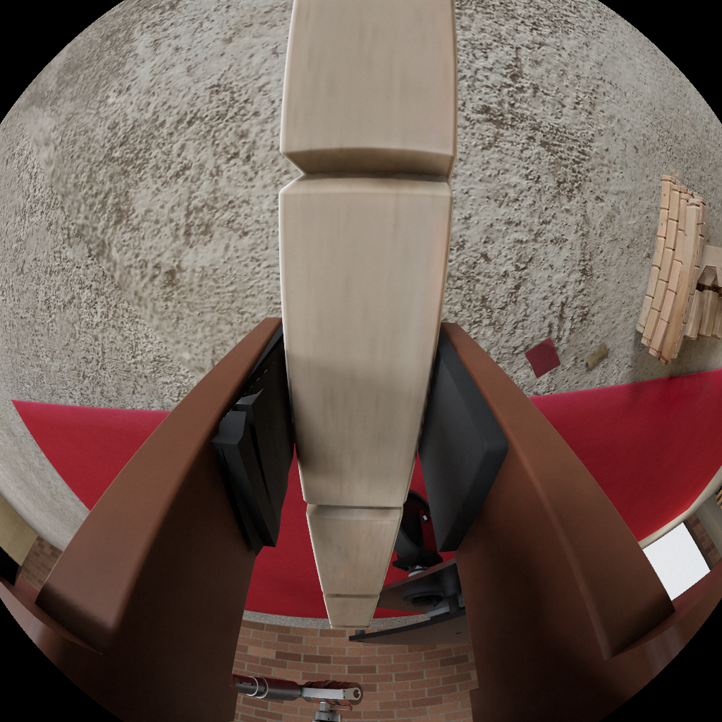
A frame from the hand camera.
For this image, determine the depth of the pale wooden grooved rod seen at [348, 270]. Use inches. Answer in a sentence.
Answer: I'd estimate 1.6 inches.
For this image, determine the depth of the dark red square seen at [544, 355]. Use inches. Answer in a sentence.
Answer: I'd estimate 21.3 inches.
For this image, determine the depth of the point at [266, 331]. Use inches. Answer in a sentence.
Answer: I'd estimate 2.1 inches.
